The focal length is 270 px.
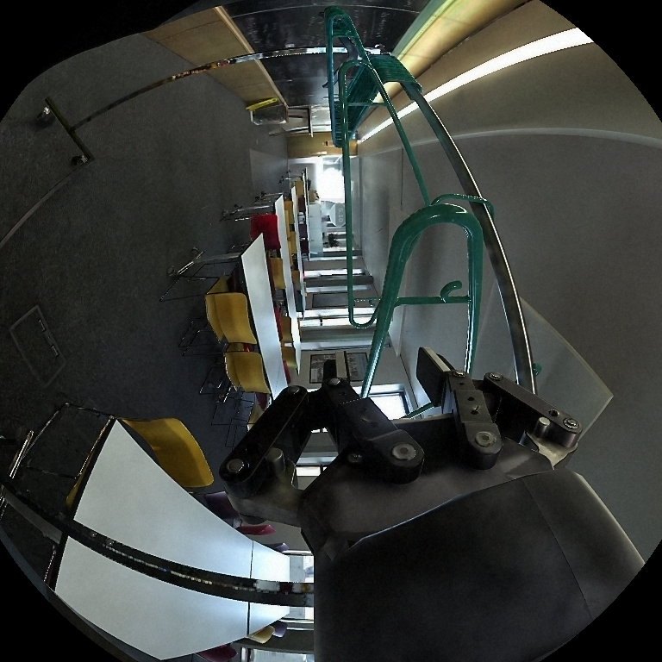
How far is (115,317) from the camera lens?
1.31 metres

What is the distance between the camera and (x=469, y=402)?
3.53 inches

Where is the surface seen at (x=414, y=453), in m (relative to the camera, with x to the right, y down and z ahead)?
(0.022, 0.033, 0.064)

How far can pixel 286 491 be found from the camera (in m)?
0.07

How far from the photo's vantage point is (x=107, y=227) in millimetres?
1175

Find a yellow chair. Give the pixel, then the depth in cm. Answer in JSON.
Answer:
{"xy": [183, 458], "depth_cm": 100.9}

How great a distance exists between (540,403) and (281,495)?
0.350 feet

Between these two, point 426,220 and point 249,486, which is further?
point 426,220

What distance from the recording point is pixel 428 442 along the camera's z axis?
80 millimetres

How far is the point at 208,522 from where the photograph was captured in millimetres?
943

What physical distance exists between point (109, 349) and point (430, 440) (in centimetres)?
181.4

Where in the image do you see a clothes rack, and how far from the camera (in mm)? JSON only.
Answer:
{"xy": [177, 571], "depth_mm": 195}

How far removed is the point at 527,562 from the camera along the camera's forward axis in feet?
0.06

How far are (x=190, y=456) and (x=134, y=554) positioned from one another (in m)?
0.94

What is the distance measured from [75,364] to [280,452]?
159.8 centimetres

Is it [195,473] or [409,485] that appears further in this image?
[195,473]

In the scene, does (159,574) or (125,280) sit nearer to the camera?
(159,574)

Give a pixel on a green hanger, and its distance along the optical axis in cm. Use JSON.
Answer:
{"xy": [474, 256], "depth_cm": 11.7}

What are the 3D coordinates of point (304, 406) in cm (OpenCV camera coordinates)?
(-1.1, 3.2, 11.0)

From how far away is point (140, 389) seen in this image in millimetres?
1537
